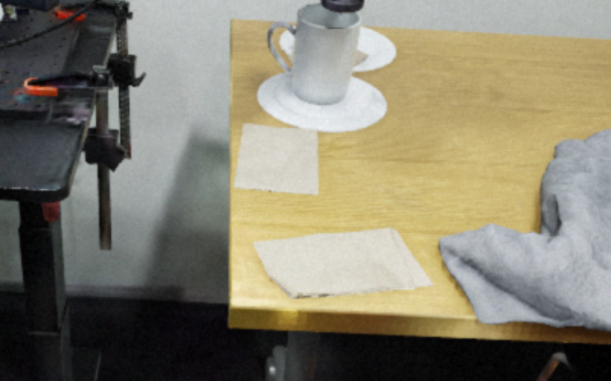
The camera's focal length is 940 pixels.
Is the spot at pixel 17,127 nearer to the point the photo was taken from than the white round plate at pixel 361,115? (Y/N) Y
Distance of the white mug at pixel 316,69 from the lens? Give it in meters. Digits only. 1.31
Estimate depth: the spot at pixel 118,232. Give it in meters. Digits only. 2.04
